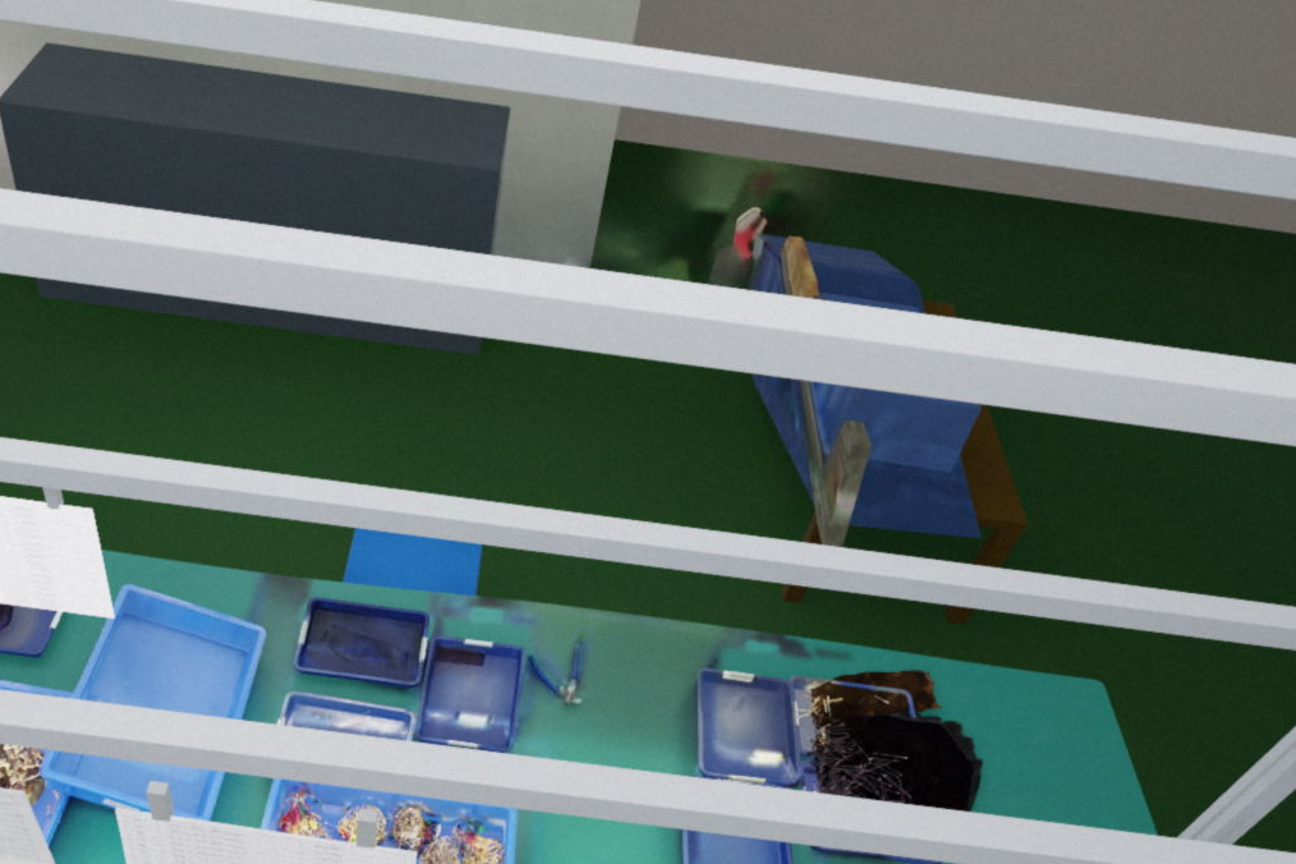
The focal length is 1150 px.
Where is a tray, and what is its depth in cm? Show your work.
Location: (442, 717)
Edges: (423, 688), (520, 700)
Apparent size = sqrt((520 - 423)^2 + (700 - 688)^2) = 98 px
Real size: about 16.3 cm
Depth = focal length * real size / apparent size = 1150 * 16.3 / 98 = 191.3 cm
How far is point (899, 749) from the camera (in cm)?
190.0
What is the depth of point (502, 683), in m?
1.961
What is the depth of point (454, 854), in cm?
168.4
